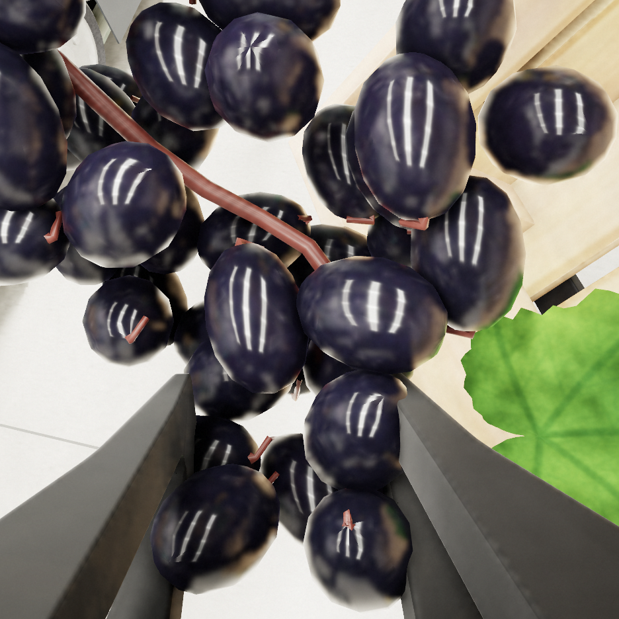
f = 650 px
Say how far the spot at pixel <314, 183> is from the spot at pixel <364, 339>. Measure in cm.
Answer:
4.4 centimetres
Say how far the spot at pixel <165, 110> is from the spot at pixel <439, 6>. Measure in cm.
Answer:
4.8 centimetres
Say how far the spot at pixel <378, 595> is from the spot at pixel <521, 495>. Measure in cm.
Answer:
3.8 centimetres
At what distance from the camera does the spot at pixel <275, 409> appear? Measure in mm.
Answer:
721 millimetres
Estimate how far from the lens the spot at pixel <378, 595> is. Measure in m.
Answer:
0.099 metres
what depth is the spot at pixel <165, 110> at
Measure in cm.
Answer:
11.0 centimetres
